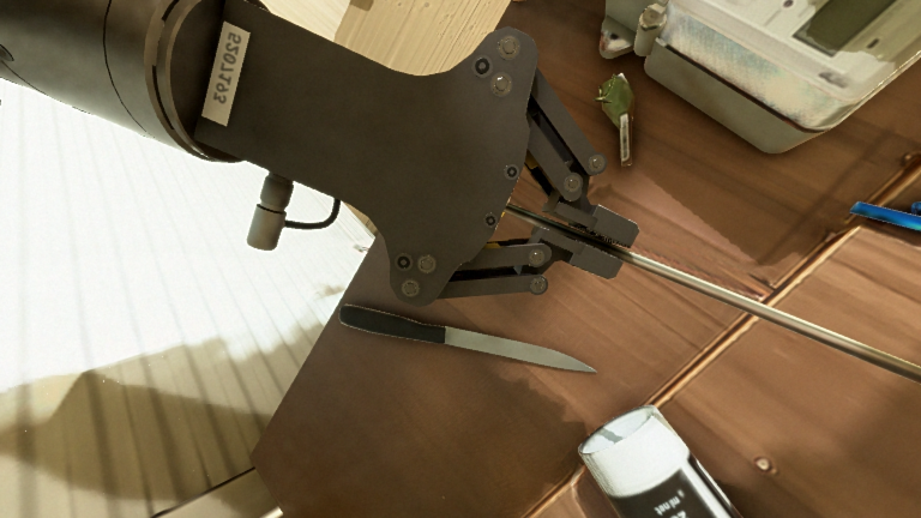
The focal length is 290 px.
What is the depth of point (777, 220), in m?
0.16
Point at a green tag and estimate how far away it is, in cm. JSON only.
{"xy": [621, 110], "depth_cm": 17.4}
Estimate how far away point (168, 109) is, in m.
0.08
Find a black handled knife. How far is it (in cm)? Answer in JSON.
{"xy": [374, 323], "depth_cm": 26.7}
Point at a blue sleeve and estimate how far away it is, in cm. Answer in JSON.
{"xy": [862, 211], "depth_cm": 13.8}
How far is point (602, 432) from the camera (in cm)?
18.7
